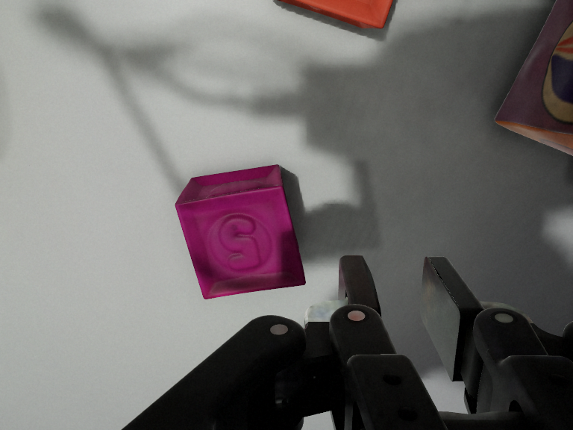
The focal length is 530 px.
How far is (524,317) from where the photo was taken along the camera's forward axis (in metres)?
0.125

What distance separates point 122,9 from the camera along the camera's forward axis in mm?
278

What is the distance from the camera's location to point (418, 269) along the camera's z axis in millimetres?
333

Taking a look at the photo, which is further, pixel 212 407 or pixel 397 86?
pixel 397 86

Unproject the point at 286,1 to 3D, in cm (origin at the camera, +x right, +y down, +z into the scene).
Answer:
(0.0, -11.0, 27.5)

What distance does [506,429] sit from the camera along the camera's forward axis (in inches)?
3.66

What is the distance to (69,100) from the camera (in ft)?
0.963

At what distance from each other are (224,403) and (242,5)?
0.760ft

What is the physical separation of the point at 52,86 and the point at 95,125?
0.099ft

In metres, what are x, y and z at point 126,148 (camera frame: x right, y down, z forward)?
(-0.091, -0.038, 0.303)

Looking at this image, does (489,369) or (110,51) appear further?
(110,51)

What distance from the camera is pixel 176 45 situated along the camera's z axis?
285 millimetres

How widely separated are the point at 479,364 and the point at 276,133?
200mm

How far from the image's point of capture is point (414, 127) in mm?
302

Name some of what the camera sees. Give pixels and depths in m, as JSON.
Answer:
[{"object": "magenta block", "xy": [233, 251], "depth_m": 0.272}]

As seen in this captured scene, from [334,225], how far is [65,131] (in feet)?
0.537

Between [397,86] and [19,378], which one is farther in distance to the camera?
[19,378]

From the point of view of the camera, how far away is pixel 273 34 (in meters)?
0.284
